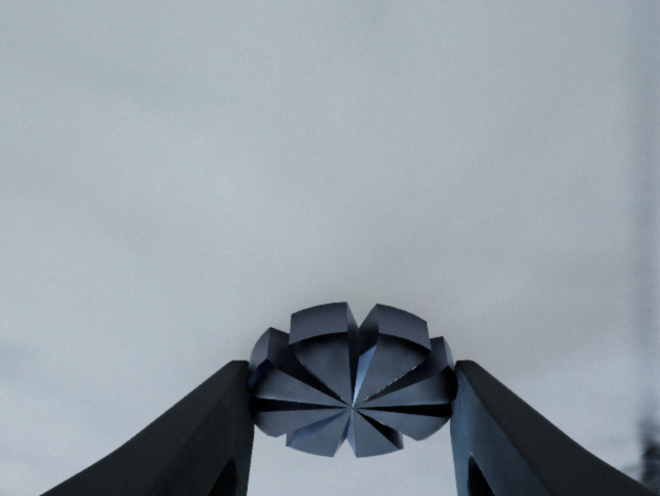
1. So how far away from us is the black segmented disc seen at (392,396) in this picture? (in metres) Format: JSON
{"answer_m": 0.088}
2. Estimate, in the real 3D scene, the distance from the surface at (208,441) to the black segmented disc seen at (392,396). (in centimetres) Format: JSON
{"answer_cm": 3.1}
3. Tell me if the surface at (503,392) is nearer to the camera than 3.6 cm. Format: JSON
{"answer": false}
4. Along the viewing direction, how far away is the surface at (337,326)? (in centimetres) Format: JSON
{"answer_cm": 8.1}
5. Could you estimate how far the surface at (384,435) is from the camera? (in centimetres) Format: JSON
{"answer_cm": 9.6}
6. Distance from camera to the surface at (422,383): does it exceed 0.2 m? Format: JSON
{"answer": false}
